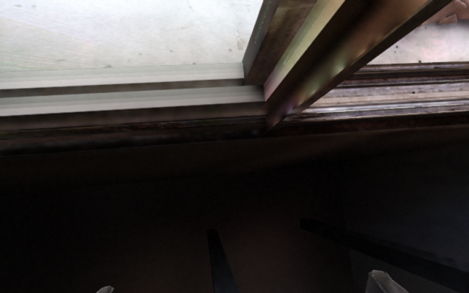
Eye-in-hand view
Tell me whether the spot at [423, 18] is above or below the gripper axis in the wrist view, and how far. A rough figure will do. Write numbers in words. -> Up: eight centimetres
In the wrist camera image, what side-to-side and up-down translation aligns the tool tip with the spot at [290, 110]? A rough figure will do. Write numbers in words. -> Right: five centimetres, then up: zero centimetres
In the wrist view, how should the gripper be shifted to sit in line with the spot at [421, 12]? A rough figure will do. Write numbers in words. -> Right: ten centimetres, then up: eight centimetres
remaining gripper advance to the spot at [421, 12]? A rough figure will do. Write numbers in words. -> Ten centimetres
